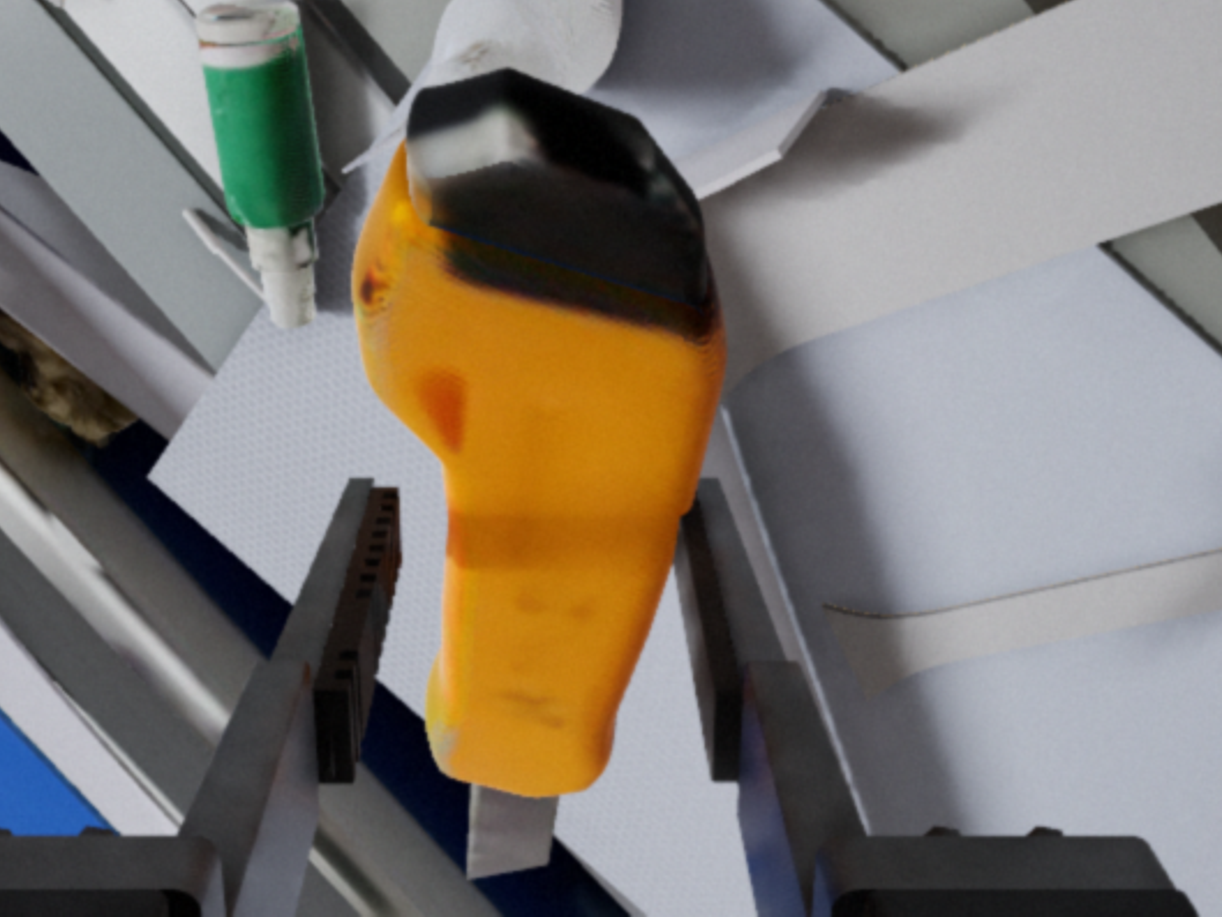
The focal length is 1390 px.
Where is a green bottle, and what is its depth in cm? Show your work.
Pixel: (276, 132)
Endpoints: (219, 171), (318, 154)
Size in the image = √((318 - 219)² + (171 - 154)²) = 100 px
Real size ≈ 3.0 cm
Depth = focal length · real size / size in the image = 1390 · 3.0 / 100 = 41.7 cm
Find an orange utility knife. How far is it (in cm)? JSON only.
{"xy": [576, 578], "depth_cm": 19.9}
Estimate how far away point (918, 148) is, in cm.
35.9
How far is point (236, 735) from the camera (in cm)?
13.4
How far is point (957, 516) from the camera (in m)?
0.405
